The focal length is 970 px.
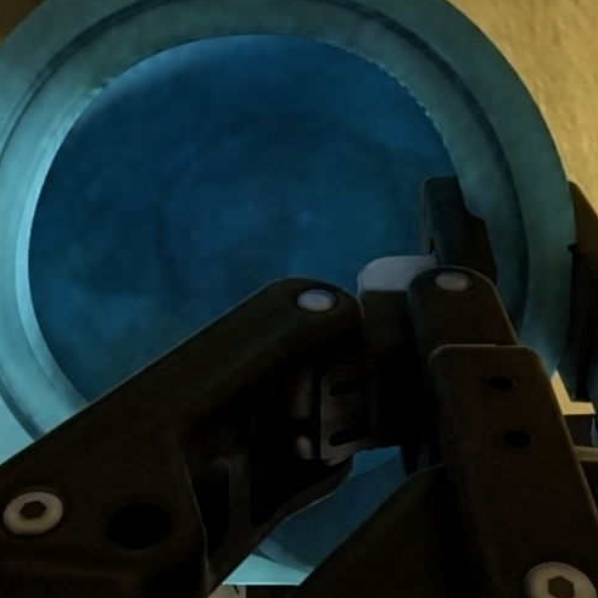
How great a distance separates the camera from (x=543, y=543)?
0.080 meters

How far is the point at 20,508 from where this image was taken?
0.287 feet

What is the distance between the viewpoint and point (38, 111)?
15.1 centimetres

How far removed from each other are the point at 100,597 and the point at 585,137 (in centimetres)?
24.5

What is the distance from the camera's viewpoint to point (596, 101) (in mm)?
271

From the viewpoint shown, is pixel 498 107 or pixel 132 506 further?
pixel 498 107

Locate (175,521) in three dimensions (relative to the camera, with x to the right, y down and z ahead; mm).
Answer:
(-11, 20, 87)

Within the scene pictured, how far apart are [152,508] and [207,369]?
23 millimetres

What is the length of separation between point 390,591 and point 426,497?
0.042ft

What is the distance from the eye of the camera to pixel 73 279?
0.206 meters

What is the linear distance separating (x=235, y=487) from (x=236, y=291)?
11.6 cm

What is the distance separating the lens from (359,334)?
0.403 ft

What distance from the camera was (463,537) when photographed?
0.280 feet

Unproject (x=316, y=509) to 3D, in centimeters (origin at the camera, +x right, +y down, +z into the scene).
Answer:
(0.3, 3.5, 16.3)

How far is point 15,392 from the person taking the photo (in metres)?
0.157

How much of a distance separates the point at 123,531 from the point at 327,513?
0.255 feet

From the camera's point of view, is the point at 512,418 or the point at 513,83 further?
the point at 513,83

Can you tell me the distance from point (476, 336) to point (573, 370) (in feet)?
0.119

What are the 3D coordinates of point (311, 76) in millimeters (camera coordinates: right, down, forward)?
(3, -48, 208)

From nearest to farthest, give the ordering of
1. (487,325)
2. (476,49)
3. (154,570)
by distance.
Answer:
(154,570), (487,325), (476,49)

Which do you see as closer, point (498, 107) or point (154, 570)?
point (154, 570)

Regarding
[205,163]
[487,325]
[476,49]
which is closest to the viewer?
[487,325]

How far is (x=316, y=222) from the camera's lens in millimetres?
221
